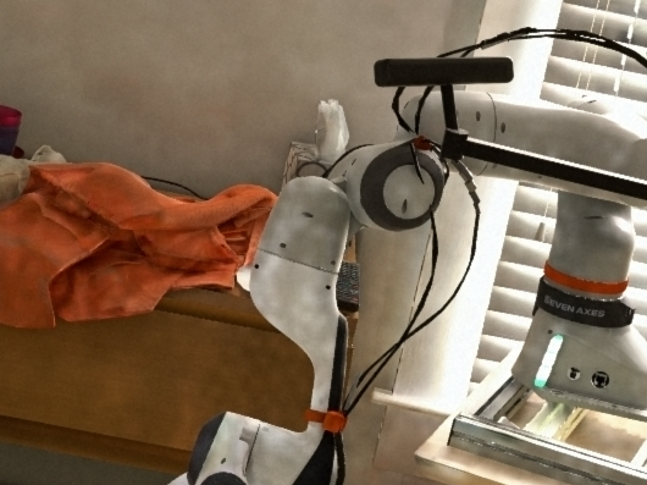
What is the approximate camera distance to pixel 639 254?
11.744ft

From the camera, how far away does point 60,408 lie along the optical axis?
322.8cm

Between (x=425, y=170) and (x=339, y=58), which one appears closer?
(x=425, y=170)

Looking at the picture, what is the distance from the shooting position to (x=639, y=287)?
3593 mm

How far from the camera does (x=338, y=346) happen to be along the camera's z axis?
110.08 inches

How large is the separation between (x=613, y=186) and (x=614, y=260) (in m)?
0.520

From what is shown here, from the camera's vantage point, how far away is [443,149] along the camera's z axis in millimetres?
2394

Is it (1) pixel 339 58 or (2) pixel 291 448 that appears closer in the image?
(2) pixel 291 448

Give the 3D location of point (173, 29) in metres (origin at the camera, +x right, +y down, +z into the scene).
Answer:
(-0.244, -0.346, 3.572)

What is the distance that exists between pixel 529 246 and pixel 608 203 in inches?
24.37

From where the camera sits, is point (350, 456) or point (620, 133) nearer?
point (620, 133)

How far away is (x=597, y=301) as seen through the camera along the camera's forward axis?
2.940 meters

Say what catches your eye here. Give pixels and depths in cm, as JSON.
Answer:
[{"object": "orange towel", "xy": [87, 230], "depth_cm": 315.3}, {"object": "tissue", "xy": [332, 125], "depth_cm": 348.3}]

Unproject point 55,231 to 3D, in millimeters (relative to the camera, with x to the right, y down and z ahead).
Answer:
(-385, -16, 3137)

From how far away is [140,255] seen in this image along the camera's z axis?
3.183m

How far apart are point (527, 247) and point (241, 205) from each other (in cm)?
59.0

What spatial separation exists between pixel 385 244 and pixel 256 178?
0.790 feet

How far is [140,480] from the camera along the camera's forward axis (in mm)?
3474
